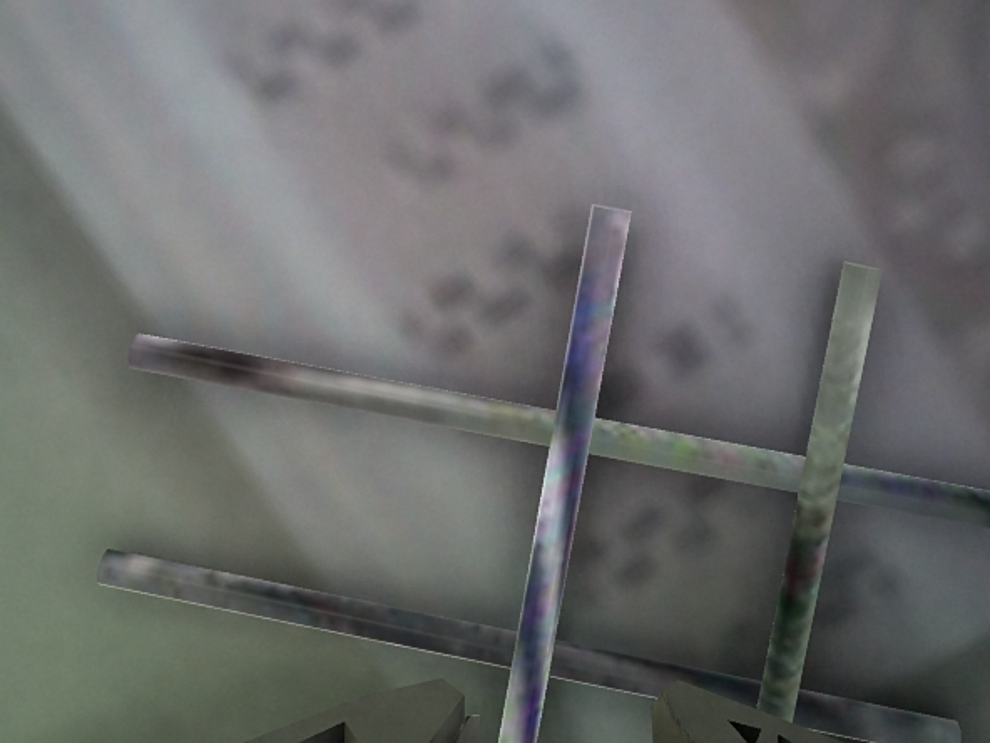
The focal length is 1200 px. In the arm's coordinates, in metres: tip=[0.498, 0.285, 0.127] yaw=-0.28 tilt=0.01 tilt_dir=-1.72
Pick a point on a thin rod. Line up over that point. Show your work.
Thin rod: pixel (780, 670)
Spot straight below the gripper: (566, 574)
Error right in the image ≈ 0.026 m
Error up in the image ≈ -0.008 m
Image right, in the arm's axes = (cos(yaw), sin(yaw)) = (cos(-0.28), sin(-0.28)) = (0.961, -0.276)
Image up, in the arm's axes = (-sin(yaw), cos(yaw)) = (0.276, 0.961)
Move = error right × image right + error up × image up = 0.026 × (0.961, -0.276) + (-0.008) × (0.276, 0.961) = (0.023, -0.015) m
Target = tip + move = (0.498, 0.285) + (0.023, -0.015) = (0.521, 0.270) m
Length of the move = √(0.023² + (-0.015)²) = 0.027 m
Lined up before moving (within 0.02 m)? 0.027 ≥ 0.02, so no
